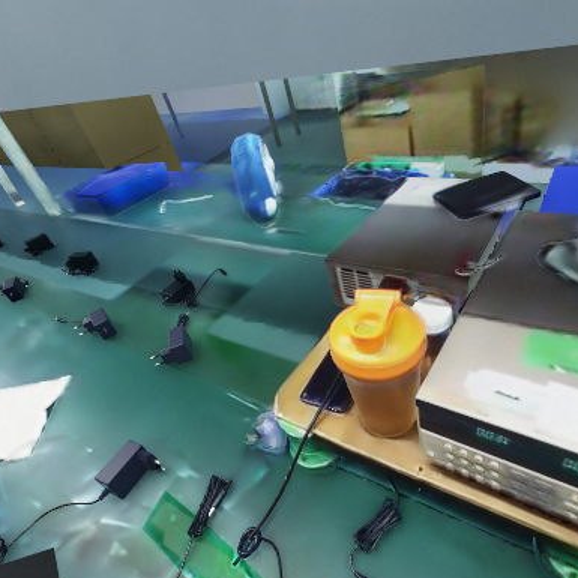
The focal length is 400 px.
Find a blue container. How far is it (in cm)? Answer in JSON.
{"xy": [102, 198], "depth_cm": 135.6}
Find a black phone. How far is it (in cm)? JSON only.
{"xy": [466, 197], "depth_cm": 64.1}
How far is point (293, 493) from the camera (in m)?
0.49
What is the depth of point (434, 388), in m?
0.36
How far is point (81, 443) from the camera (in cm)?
61.9
